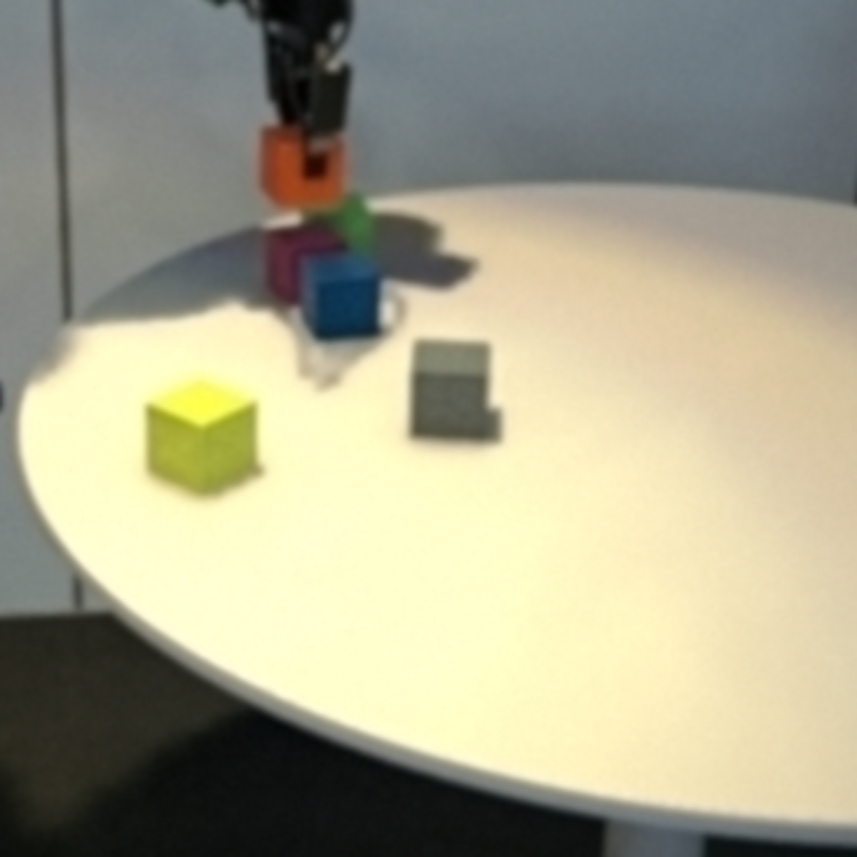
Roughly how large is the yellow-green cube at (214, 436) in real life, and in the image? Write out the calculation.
Real size ≈ 7.4 cm
Edges: (145, 436), (256, 436)
Apparent size = 256 − 145 = 111 px
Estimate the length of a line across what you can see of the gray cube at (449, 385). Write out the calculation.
Real size ≈ 7.0 cm
Edges: (449, 341), (449, 439)
Apparent size = 439 − 341 = 98 px
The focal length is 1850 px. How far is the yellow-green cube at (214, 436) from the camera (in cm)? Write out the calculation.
Depth = focal length × real size / apparent size = 1850 × 7.4 / 111 = 123.3 cm
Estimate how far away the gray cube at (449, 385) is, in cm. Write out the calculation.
Depth = focal length × real size / apparent size = 1850 × 7.0 / 98 = 132.1 cm
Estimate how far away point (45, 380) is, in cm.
138.1
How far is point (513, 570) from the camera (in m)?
1.12
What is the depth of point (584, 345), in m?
1.45
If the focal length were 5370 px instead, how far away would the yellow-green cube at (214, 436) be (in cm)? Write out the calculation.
Depth = focal length × real size / apparent size = 5370 × 7.4 / 111 = 358.0 cm
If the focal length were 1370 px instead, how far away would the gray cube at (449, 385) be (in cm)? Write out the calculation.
Depth = focal length × real size / apparent size = 1370 × 7.0 / 98 = 97.9 cm
